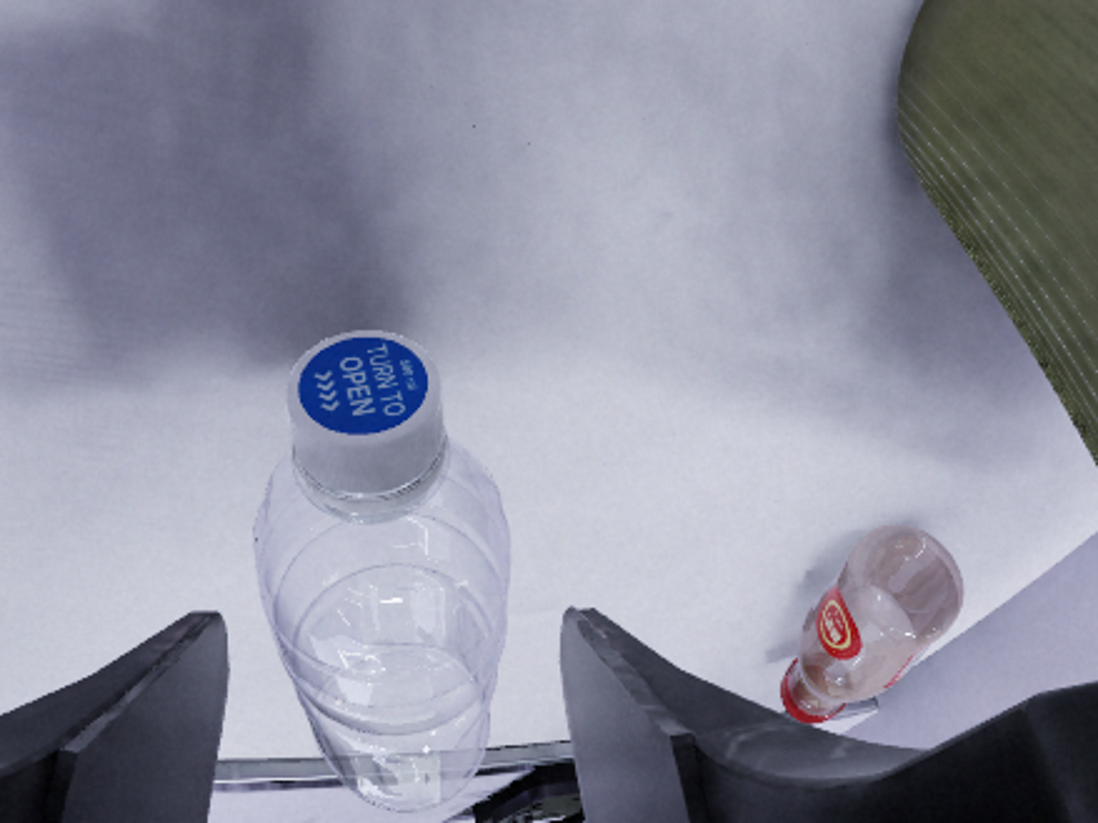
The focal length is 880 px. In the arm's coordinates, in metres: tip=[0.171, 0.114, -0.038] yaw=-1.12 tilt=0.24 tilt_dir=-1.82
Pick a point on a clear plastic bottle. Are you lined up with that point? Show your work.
Clear plastic bottle: at (346, 601)
Where the gripper would land: (357, 449)
Gap right in the image ≈ -0.008 m
Gap up in the image ≈ -0.039 m
Image right, in the arm's axes = (cos(yaw), sin(yaw)) = (cos(-1.12), sin(-1.12)) = (0.436, -0.900)
Image up, in the arm's axes = (-sin(yaw), cos(yaw)) = (0.900, 0.436)
Move = gap right · image right + gap up · image up = -0.008 · (0.436, -0.900) + (-0.039) · (0.900, 0.436) = (-0.039, -0.010) m
Goal = tip + move = (0.171, 0.114) + (-0.039, -0.010) = (0.132, 0.104) m
Distance to move = √((-0.039)² + (-0.010)²) = 0.040 m
Lined up (within 0.02 m)? 0.040 ≥ 0.02, so no
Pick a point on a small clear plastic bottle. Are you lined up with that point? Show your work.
Small clear plastic bottle: at (876, 626)
Where the gripper would land: (357, 449)
Gap right in the image ≈ 0.205 m
Gap up in the image ≈ -0.190 m
Image right, in the arm's axes = (cos(yaw), sin(yaw)) = (cos(-1.12), sin(-1.12)) = (0.436, -0.900)
Image up, in the arm's axes = (-sin(yaw), cos(yaw)) = (0.900, 0.436)
Move = gap right · image right + gap up · image up = 0.205 · (0.436, -0.900) + (-0.190) · (0.900, 0.436) = (-0.082, -0.267) m
Goal = tip + move = (0.171, 0.114) + (-0.082, -0.267) = (0.089, -0.153) m
Distance to move = √((-0.082)² + (-0.267)²) = 0.279 m
Lined up (within 0.02 m)? 0.279 ≥ 0.02, so no
